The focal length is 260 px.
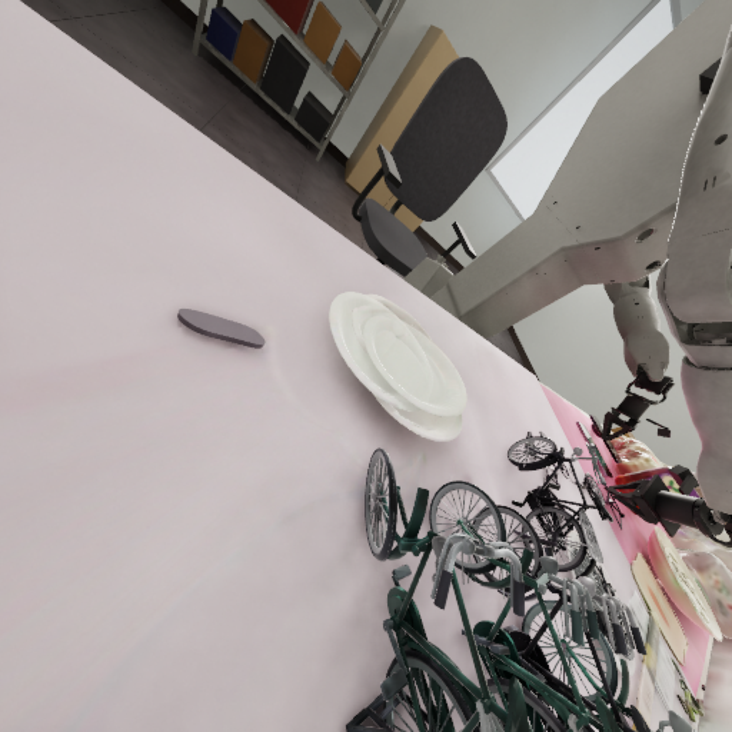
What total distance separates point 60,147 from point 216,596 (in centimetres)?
30.0

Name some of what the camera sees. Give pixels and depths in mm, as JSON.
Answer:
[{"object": "beige fly swatter", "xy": [654, 602], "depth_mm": 509}, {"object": "green bicycle", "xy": [509, 662], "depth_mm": 164}, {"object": "grey oval slab", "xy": [223, 325], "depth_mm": 187}]

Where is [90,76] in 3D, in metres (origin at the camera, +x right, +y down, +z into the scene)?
(-0.237, -0.249, 0.223)

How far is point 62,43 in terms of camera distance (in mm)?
220

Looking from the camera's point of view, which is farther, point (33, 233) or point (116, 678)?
point (33, 233)

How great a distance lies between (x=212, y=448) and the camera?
0.153m

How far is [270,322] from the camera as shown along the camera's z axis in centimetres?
22.4

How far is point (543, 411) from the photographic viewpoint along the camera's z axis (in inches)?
25.54

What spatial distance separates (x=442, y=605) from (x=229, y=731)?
10.7cm

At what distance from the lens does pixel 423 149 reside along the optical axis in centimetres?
124.4

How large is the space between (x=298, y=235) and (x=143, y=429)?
0.263m

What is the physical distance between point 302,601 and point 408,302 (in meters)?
0.383

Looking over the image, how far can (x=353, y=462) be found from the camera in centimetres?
21.2

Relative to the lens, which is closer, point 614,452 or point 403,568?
point 403,568

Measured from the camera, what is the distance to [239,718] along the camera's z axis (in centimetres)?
11.2

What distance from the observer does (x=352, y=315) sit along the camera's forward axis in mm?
283

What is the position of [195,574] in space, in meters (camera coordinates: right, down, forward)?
(-0.082, 0.100, 0.124)

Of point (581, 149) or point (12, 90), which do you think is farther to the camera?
point (581, 149)
